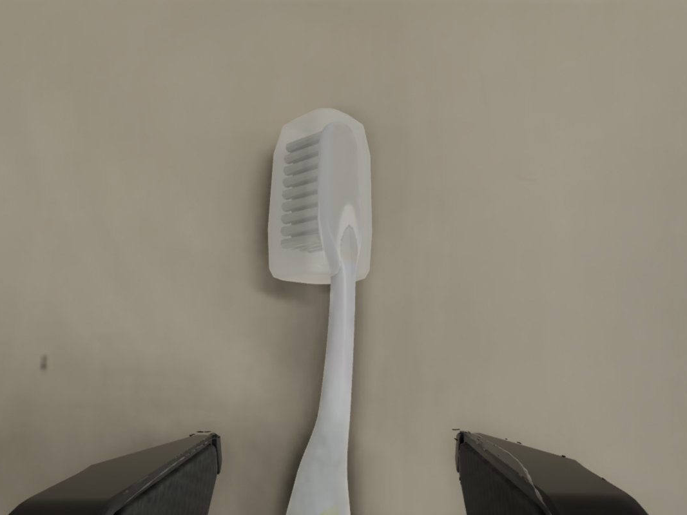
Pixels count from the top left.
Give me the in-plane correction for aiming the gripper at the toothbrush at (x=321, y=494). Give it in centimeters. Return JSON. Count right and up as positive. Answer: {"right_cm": -0.5, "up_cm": -2.4}
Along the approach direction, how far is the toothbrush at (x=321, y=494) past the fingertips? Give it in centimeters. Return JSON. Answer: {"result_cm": 1.5}
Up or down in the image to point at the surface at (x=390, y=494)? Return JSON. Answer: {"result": "down"}
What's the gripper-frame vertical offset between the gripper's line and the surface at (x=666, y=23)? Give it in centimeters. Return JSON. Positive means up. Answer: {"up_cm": 6.5}
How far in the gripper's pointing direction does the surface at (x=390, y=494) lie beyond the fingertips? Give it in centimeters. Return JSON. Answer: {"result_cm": 2.8}
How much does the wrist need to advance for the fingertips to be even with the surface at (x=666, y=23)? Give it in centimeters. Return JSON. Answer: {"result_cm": 7.5}
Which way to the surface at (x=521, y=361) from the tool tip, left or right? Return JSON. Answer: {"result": "right"}
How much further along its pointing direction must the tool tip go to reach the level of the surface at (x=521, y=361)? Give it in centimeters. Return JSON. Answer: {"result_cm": 4.0}
